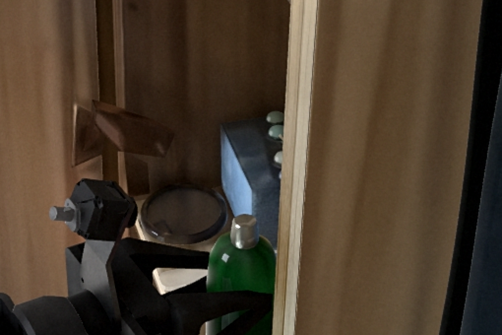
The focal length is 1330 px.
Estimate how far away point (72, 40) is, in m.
1.001
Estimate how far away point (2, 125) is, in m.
1.034
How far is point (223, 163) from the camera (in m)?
1.103
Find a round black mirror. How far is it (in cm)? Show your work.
Location: (200, 216)
Edge pixels: (141, 213), (227, 213)
Size in the image = 227 - 141 = 86 px
Physical size ≈ 7.0 cm
Distance = focal length * physical size / size in the image = 1330 * 7.0 / 86 = 108.3 cm
